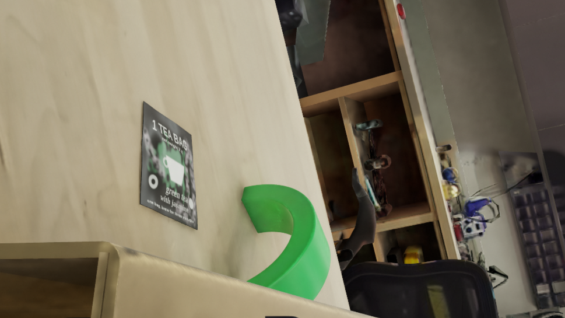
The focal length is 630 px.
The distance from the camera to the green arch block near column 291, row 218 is 51.2 cm.
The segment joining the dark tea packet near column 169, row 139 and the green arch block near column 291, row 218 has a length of 13.2 cm.
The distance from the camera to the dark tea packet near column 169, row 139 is 43.0 cm.
